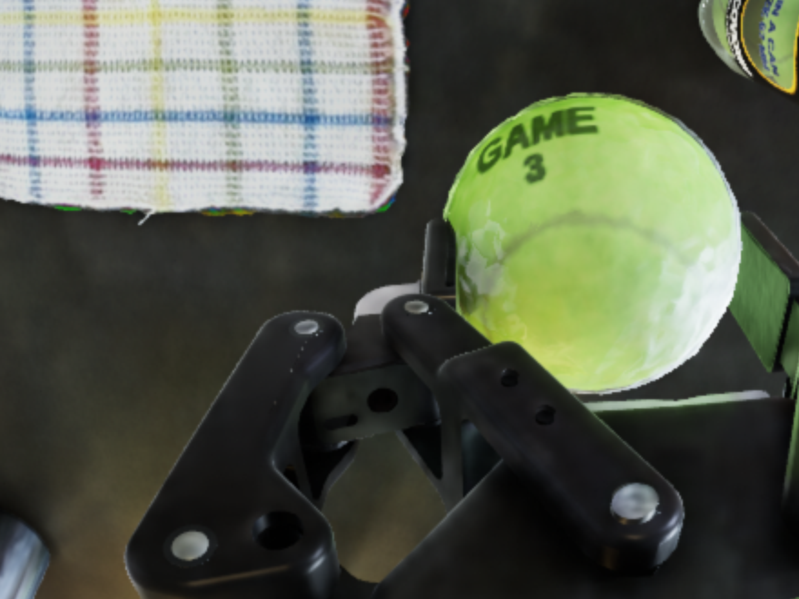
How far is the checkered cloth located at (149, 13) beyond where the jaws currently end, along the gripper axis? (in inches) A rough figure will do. 9 in
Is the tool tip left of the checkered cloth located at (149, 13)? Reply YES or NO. NO
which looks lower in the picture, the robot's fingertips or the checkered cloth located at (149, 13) the robot's fingertips
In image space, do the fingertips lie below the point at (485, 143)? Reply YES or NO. YES
